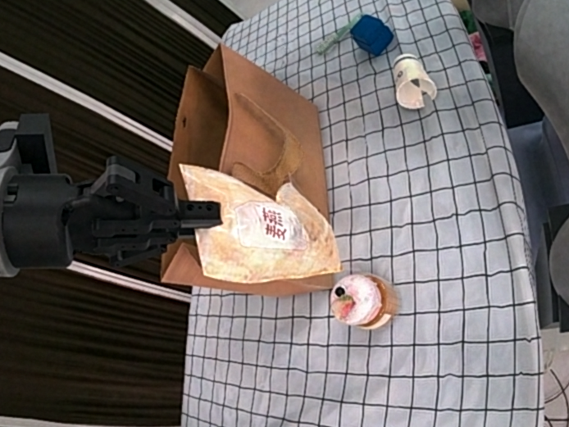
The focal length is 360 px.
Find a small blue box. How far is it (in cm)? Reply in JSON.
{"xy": [379, 35], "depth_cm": 63.6}
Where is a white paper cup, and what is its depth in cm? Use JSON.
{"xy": [408, 67], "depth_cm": 54.0}
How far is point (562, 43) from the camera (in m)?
0.114
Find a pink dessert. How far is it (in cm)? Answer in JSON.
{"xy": [364, 293], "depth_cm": 44.6}
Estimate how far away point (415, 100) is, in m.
0.581
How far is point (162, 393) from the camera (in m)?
1.079
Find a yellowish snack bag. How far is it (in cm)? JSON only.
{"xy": [230, 248], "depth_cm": 28.4}
